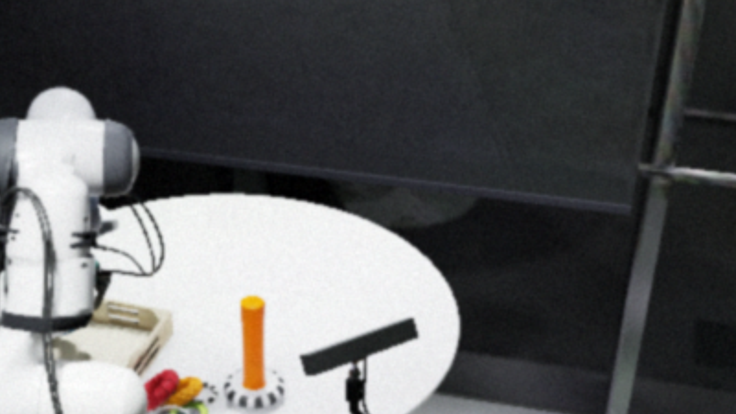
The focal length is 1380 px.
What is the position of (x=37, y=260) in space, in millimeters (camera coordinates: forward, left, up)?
(1719, 414, -67)

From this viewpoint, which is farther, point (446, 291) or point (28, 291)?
point (446, 291)

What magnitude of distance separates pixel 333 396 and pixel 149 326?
386mm

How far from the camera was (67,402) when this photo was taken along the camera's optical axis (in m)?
1.734

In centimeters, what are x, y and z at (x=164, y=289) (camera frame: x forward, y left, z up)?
(266.5, 39.4, -16.0)

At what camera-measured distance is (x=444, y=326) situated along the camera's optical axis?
2584mm

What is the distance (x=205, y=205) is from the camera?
295.4 centimetres

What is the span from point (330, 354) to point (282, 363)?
0.616 meters

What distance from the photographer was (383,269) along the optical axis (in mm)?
2751

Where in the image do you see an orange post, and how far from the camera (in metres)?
(264, 381), 2.366 metres

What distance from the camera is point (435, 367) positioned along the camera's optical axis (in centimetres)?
247.3

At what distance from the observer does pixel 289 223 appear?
289.7cm

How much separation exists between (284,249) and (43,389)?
1105mm

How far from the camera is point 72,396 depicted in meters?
1.735

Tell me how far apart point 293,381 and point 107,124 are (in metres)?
0.746

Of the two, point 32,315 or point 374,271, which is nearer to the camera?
point 32,315

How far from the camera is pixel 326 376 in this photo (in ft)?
8.003

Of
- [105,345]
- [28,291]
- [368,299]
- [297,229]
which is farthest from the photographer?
[297,229]
